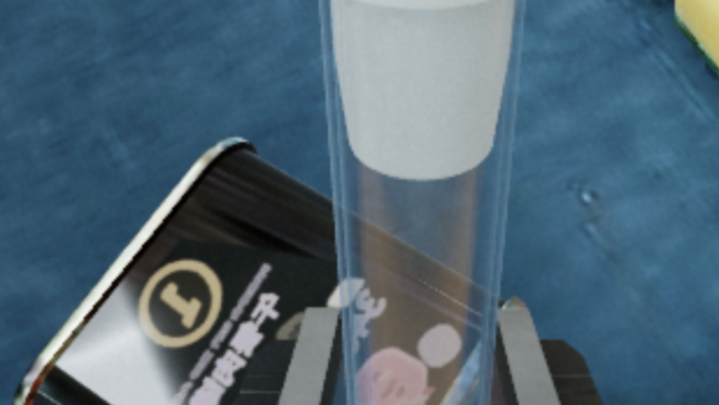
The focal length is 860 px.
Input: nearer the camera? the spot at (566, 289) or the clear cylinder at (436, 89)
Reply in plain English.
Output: The clear cylinder at (436, 89).
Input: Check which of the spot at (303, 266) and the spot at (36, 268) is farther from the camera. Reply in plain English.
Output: I'd go with the spot at (36, 268).
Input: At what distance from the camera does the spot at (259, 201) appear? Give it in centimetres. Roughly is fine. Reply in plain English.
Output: I'd estimate 23 cm.
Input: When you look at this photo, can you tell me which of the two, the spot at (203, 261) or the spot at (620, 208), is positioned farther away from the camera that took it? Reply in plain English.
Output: The spot at (620, 208).
